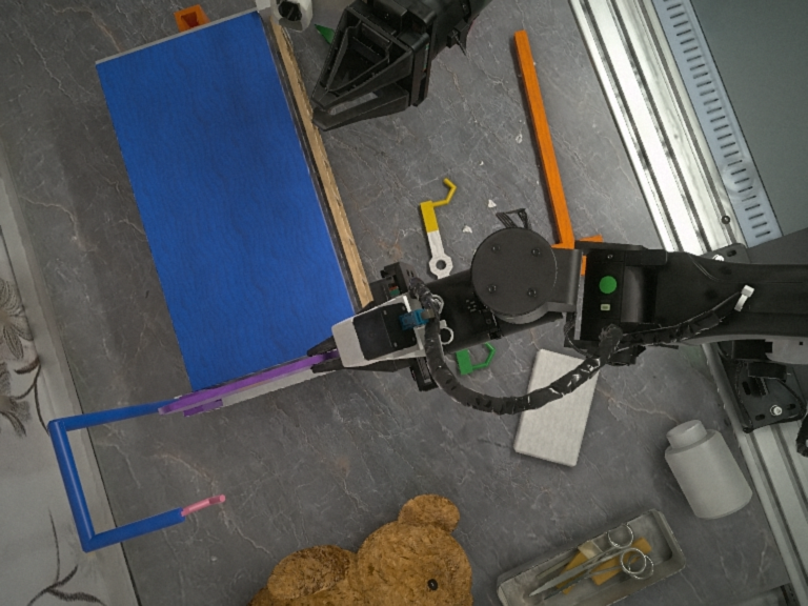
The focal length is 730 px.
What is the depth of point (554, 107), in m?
0.867
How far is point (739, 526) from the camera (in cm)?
82.5
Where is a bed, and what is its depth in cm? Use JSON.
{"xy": [254, 295], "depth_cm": 76.5}
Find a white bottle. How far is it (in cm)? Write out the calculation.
Location: (695, 462)
Endpoints: (678, 483), (732, 455)
Span in pixels = sqrt((732 - 678)^2 + (483 - 455)^2) = 61 px
Real span ≈ 6.3 cm
Depth = focal length * real span / span in pixels = 730 * 6.3 / 61 = 75.4 cm
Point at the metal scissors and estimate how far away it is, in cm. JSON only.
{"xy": [557, 580], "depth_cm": 81.5}
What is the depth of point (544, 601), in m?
0.826
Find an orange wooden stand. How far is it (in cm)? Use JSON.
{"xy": [529, 76], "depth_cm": 85.6}
